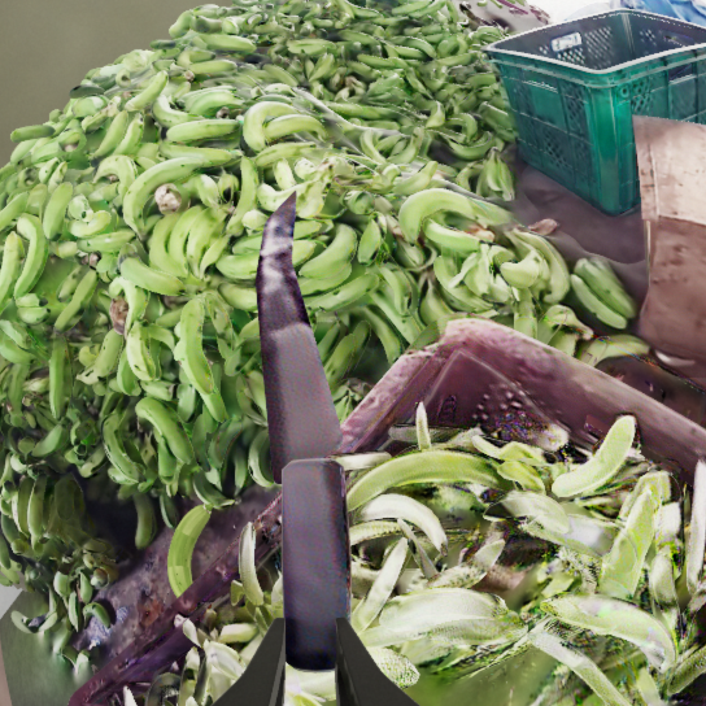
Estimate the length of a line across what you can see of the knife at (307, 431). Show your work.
Actual size ≈ 2.4 cm
Opposite edges: (268, 435), (341, 429)
Apparent size = sqrt((341 - 268)^2 + (435 - 429)^2) = 73 px
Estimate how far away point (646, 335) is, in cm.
40.2
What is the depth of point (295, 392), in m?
0.138
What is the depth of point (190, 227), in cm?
54.8
